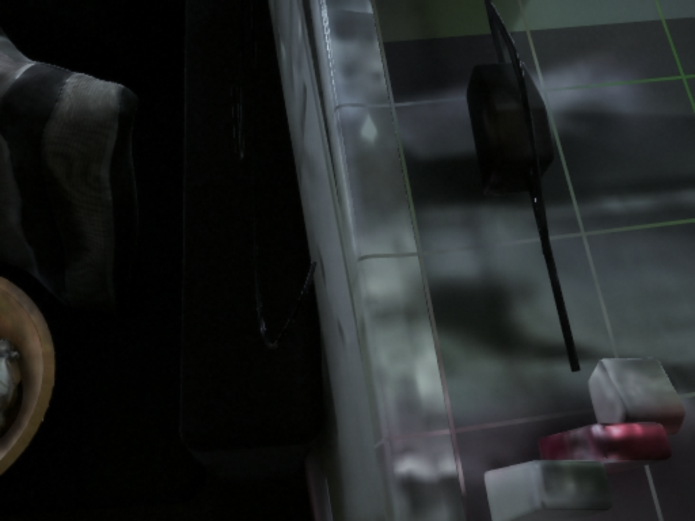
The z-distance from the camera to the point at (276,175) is 38.4 inches.
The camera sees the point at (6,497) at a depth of 37.6 inches.
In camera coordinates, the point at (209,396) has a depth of 34.0 inches.
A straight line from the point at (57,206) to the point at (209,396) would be 11.9 inches long.
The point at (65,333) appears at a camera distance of 41.2 inches.
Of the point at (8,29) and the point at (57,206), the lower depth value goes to the point at (57,206).
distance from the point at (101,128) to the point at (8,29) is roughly 17.3 inches
